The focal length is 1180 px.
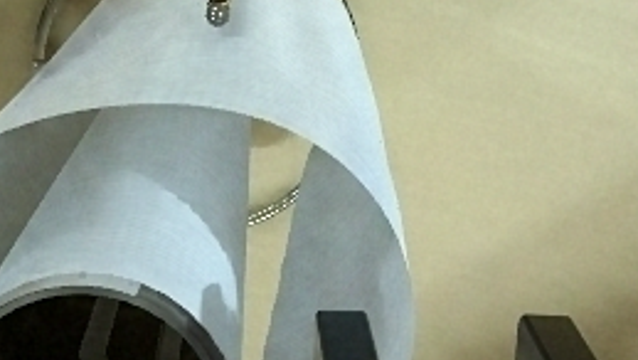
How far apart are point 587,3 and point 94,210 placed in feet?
0.968

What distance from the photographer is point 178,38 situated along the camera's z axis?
22.0 cm

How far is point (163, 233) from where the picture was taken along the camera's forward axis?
0.200 metres

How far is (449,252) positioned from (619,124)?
83 millimetres

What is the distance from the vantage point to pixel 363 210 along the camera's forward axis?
29.5 centimetres

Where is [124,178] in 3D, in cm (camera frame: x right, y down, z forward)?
(-3.7, 0.0, 22.4)

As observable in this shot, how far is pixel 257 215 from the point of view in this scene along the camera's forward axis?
0.465 metres

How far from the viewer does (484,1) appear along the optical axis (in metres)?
0.451

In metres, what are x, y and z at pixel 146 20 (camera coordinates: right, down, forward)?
(-0.040, -0.037, 0.271)

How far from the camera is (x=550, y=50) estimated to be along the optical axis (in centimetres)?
45.8

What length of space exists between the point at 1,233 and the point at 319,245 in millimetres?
81

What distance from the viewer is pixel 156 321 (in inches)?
10.65

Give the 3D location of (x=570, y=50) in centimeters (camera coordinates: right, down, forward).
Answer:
(9.6, -5.0, 45.8)

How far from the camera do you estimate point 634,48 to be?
459 mm

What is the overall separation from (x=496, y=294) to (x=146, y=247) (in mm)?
313

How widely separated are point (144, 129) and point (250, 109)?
0.098 meters

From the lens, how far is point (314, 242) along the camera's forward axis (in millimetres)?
311

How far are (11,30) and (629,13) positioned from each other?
0.236m
